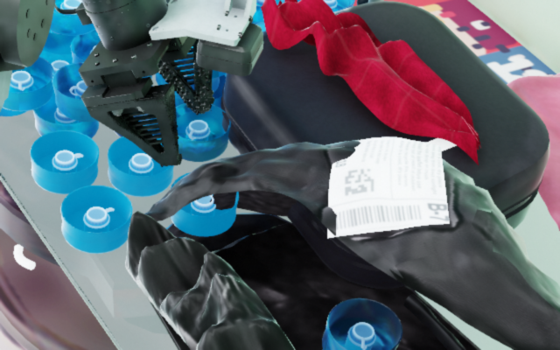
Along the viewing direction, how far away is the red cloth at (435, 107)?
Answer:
About 0.995 metres.
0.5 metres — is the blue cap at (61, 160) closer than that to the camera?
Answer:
nope
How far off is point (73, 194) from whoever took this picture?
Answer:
Looks like 0.992 metres.
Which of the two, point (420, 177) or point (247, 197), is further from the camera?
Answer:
Point (247, 197), it's more distant.
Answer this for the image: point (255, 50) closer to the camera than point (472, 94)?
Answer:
yep
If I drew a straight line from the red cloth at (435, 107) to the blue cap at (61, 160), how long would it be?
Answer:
It comes to 0.317 metres.
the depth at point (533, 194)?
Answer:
1.026 metres, roughly.
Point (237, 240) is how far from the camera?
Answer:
Somewhere near 0.996 metres.
